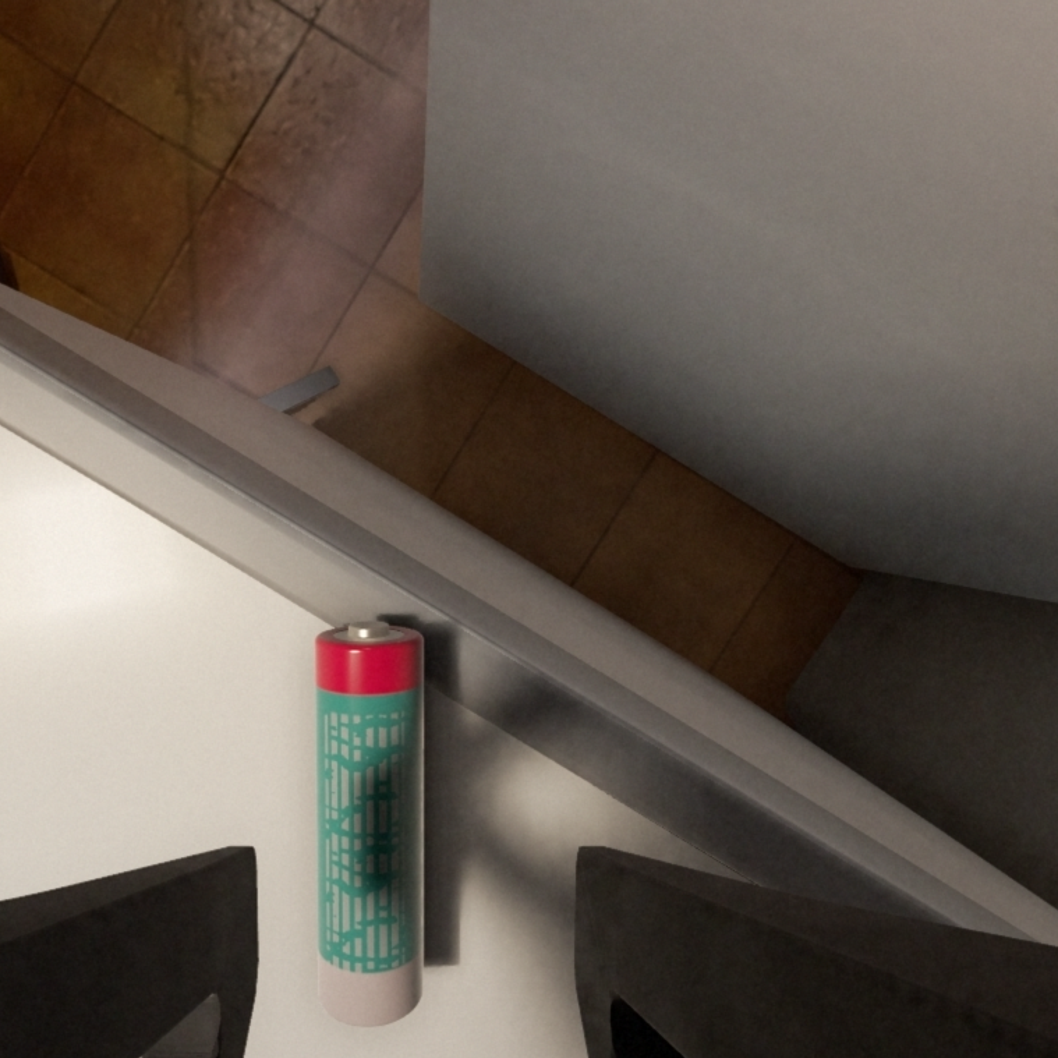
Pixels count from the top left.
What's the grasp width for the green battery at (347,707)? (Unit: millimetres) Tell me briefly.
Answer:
The width of the green battery at (347,707) is 14 millimetres.
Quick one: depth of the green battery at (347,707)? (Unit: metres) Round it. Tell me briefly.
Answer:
The green battery at (347,707) is at a depth of 0.10 metres.
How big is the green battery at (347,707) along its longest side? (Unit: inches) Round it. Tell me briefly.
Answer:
Measured end to end, the green battery at (347,707) is approximately 2 inches.
